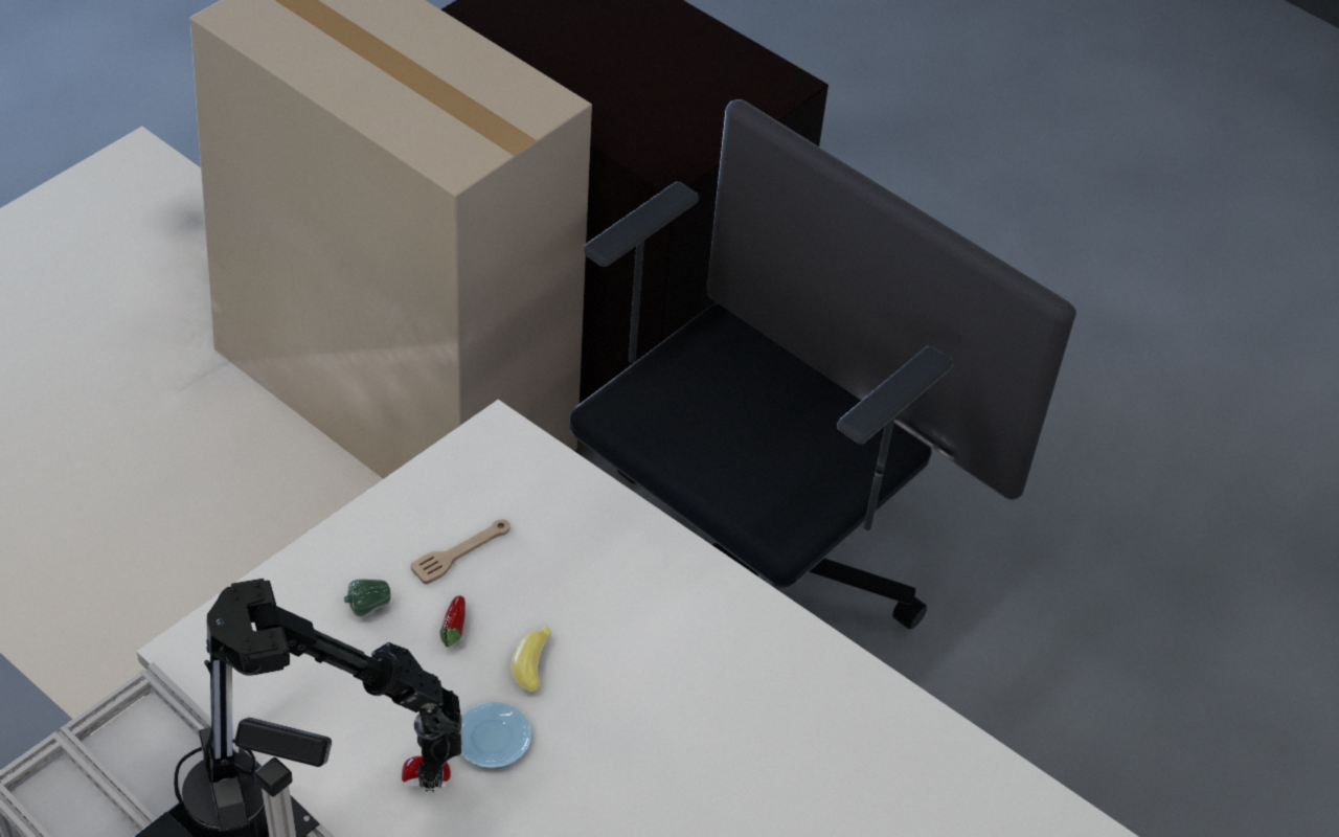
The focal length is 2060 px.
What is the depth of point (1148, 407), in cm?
396.7
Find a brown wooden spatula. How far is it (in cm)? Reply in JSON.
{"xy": [426, 568], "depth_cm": 267.9}
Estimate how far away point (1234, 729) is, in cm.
348.1
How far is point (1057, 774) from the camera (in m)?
3.40
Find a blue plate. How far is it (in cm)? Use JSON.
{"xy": [506, 727], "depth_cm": 252.5}
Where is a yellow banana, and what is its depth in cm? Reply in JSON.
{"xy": [527, 645], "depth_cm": 257.5}
